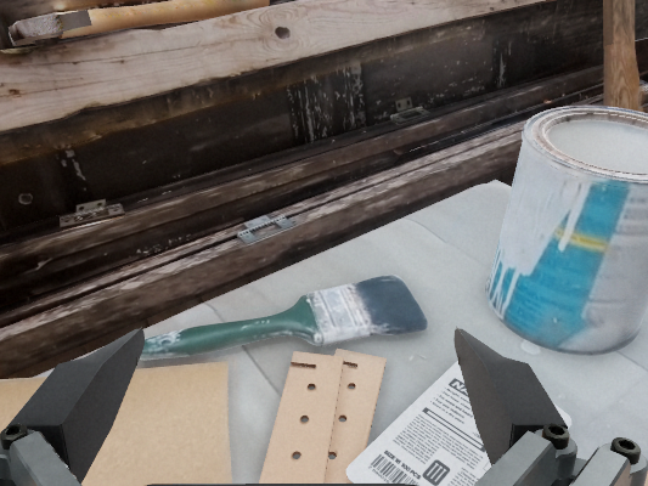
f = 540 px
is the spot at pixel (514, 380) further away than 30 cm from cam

no

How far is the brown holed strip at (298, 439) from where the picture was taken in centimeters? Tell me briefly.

It's about 30.3 cm away.

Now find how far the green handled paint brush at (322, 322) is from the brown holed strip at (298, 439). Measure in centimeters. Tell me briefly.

Straight line: 8.8 cm.

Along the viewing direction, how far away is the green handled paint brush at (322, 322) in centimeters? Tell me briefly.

About 37.0 cm.

